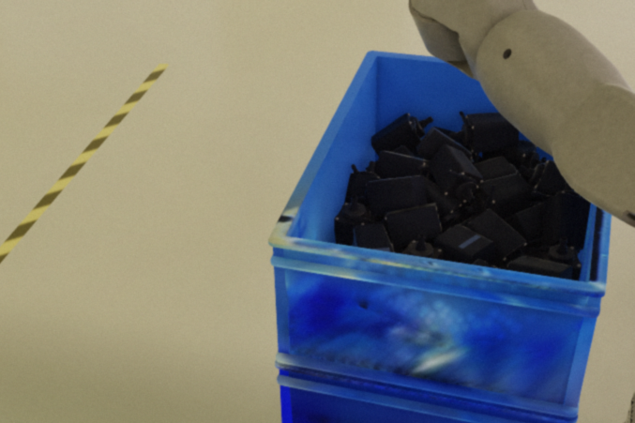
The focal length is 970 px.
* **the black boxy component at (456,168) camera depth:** 1.2 m
